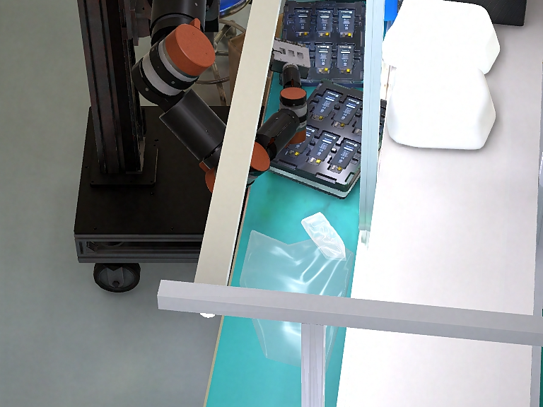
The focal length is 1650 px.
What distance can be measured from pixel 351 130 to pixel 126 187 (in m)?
0.793

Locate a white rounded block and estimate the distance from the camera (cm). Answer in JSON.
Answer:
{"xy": [419, 100], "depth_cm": 403.4}

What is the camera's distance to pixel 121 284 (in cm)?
495.0

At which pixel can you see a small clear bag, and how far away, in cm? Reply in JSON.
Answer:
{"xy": [328, 233], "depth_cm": 413.9}

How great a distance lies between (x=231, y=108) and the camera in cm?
288.3

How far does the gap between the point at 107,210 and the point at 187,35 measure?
3.261 feet

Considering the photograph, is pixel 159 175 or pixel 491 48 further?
pixel 159 175

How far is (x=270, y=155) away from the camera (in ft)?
13.205

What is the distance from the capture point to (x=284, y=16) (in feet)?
15.498

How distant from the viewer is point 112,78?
4.548m

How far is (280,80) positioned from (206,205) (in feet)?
1.492

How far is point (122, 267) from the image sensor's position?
4.920 metres

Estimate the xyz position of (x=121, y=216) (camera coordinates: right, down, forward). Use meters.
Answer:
(-0.430, 0.038, 4.737)

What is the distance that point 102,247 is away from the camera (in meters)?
4.783

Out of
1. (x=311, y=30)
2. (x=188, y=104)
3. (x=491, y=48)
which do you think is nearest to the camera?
(x=188, y=104)

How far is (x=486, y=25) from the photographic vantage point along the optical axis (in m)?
4.233

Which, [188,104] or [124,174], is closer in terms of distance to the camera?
[188,104]

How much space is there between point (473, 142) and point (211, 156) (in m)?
0.642

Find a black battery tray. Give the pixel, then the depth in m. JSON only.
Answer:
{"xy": [282, 160], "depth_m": 4.292}

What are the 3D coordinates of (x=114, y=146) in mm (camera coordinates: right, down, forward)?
(-453, -164, 4749)
